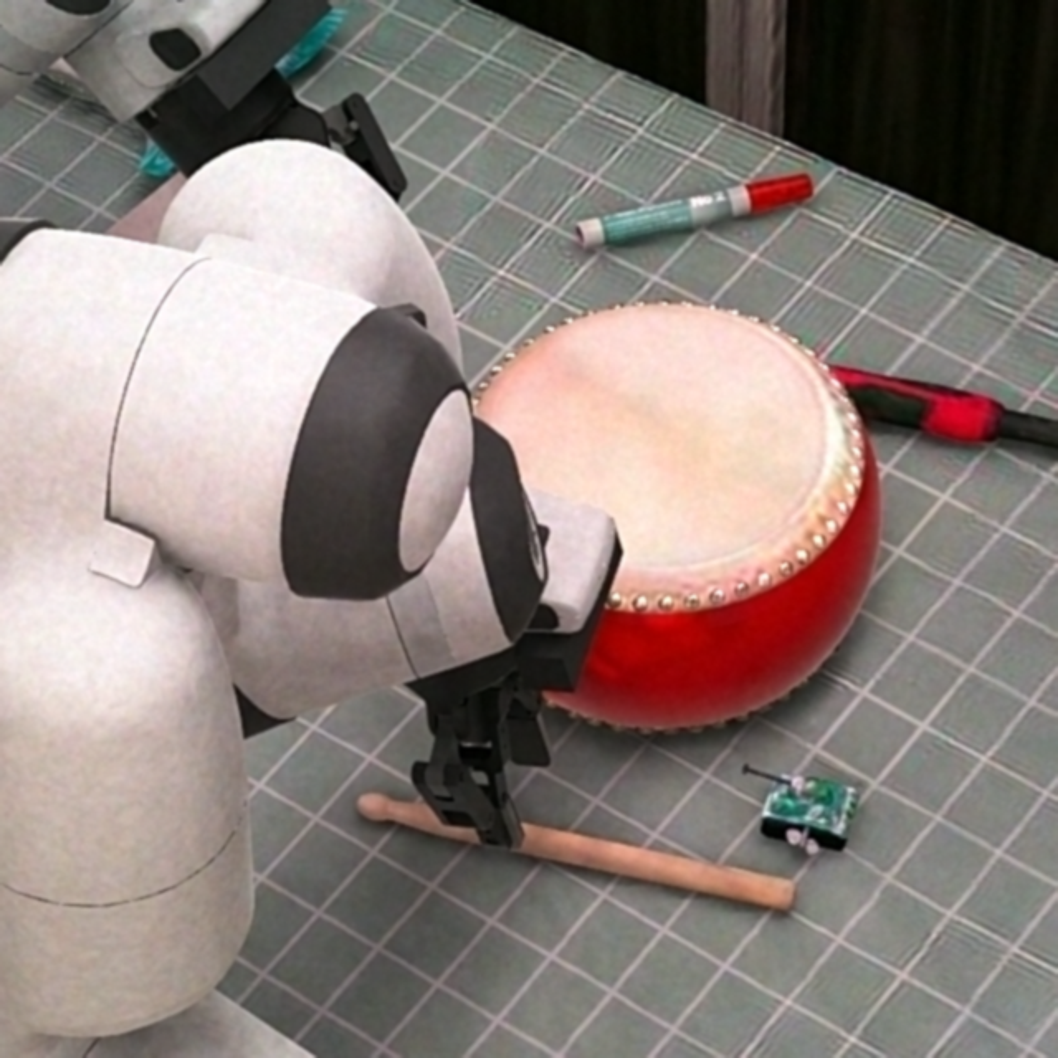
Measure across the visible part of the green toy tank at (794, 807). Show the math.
Actual size: about 3.5 cm
Edges: (786, 841), (802, 775)
Size in the image = sqrt((802 - 786)^2 + (841 - 775)^2) = 68 px
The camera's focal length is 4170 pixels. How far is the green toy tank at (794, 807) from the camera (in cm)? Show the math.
Distance from the camera = focal length * actual size / size in the image = 4170 * 3.5 / 68 = 214.6 cm
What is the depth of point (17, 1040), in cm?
160.3
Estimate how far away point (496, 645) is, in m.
1.861
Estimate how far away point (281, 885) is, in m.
2.155
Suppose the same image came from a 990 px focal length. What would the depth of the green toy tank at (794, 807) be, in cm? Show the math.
Distance from the camera = focal length * actual size / size in the image = 990 * 3.5 / 68 = 51.0 cm
